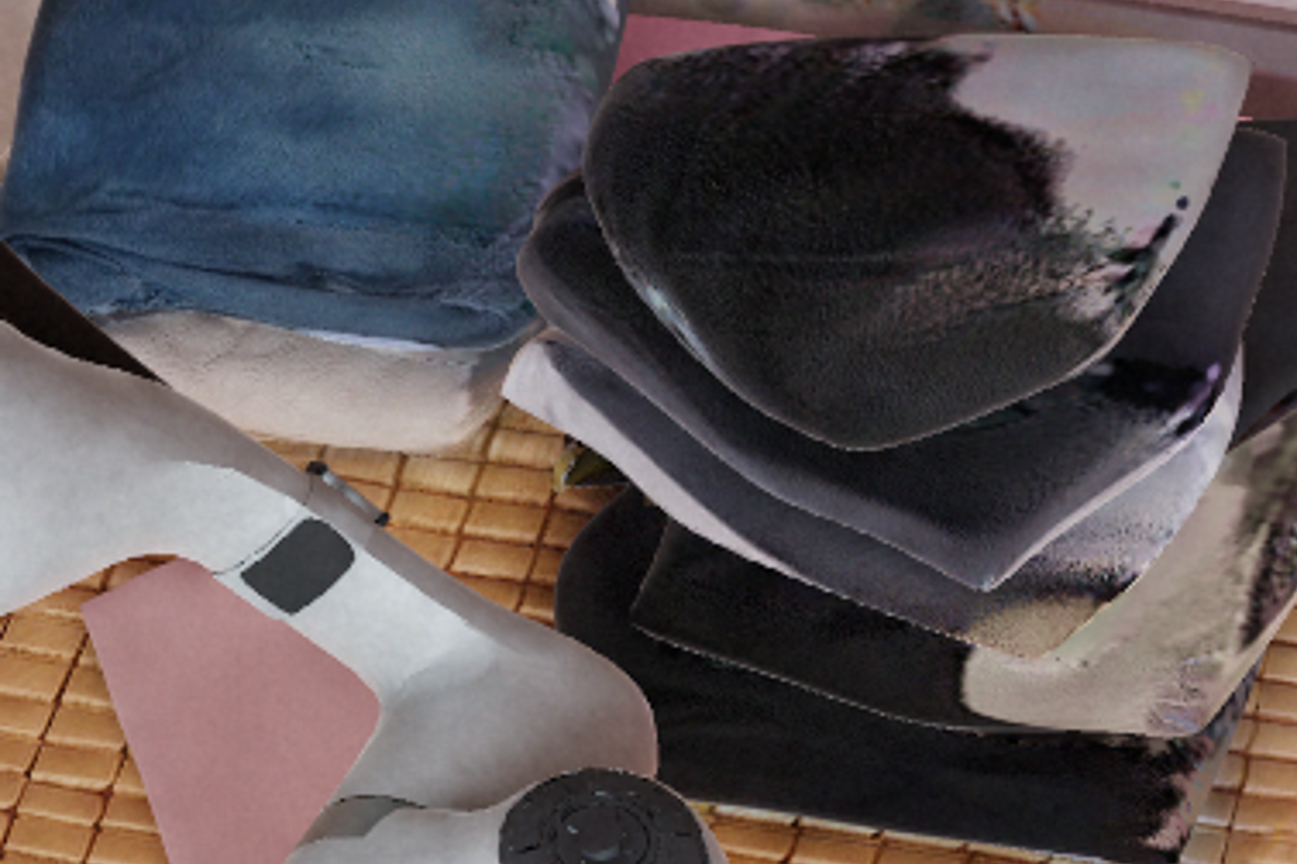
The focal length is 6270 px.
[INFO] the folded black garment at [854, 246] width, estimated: 0.24 metres
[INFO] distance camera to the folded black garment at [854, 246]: 2.57 metres
